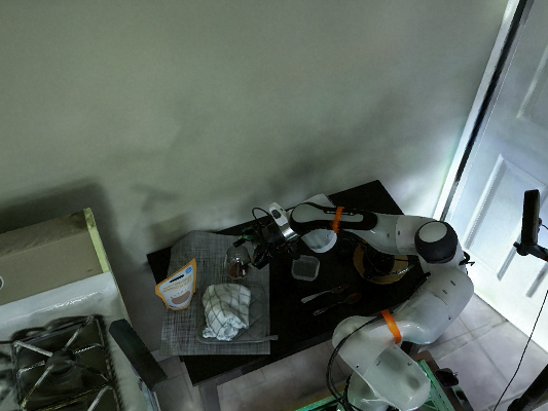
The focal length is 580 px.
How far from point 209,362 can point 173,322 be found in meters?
0.178

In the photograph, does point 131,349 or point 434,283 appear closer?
point 131,349

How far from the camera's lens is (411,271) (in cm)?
194.0

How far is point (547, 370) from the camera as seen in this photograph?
3.629 feet

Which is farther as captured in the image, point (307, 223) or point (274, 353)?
point (274, 353)

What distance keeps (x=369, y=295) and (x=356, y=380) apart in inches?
19.27

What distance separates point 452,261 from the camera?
1412mm

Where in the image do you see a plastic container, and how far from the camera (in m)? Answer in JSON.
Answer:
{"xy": [304, 268], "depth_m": 1.942}

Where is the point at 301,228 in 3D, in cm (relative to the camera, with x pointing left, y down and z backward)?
(-7.8, 6.5, -164.5)

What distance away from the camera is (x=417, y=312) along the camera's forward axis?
133.8 cm

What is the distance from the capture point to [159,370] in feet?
3.679

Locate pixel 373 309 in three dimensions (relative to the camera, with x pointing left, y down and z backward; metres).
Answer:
(-0.315, 0.330, -1.845)

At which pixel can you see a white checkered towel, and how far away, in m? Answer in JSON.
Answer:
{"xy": [227, 324], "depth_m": 1.710}

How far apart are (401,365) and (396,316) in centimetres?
11.4

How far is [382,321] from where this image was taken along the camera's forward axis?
52.95 inches

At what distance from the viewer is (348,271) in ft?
6.358

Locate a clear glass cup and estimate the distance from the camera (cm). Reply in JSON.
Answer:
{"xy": [232, 266], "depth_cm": 184.2}

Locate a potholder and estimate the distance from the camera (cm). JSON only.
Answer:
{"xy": [255, 318], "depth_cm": 181.1}

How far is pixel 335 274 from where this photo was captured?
193.0 cm

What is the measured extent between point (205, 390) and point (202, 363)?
0.101 meters
